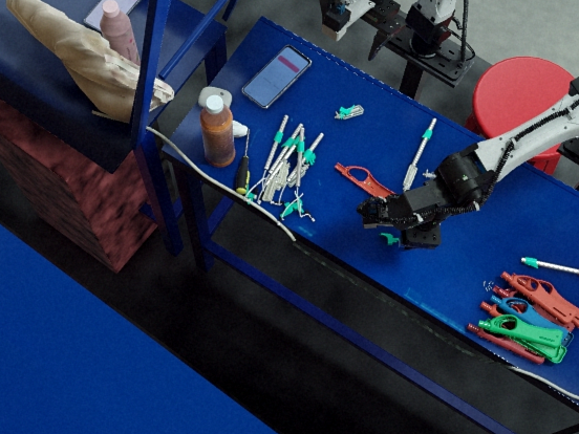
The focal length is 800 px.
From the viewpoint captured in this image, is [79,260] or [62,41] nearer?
[62,41]

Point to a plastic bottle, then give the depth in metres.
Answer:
[219,150], 1.557 metres

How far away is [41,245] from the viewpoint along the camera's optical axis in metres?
2.341

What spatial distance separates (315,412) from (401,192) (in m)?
0.827

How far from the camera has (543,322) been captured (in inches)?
58.78

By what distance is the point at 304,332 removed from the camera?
2267 mm

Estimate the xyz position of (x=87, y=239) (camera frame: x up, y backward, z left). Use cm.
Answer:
(-6.1, -214.6, 54.7)

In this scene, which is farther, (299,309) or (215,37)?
(299,309)

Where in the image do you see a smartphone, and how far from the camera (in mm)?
(293, 69), 1713 mm

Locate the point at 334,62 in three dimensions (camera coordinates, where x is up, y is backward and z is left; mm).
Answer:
(336, -1735, -97)

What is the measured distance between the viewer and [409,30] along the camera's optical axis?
69.03 inches

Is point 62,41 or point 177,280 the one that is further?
point 177,280

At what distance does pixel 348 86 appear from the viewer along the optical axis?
1713 millimetres

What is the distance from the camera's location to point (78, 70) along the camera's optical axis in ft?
5.214

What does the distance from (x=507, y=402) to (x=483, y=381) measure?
8.5 cm

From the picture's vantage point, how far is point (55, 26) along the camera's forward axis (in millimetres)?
1556

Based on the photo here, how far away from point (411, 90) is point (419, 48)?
6.83 inches

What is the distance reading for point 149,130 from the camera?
1.654 meters

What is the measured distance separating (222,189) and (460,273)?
504mm

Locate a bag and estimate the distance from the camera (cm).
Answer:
[80,52], 154.3 cm
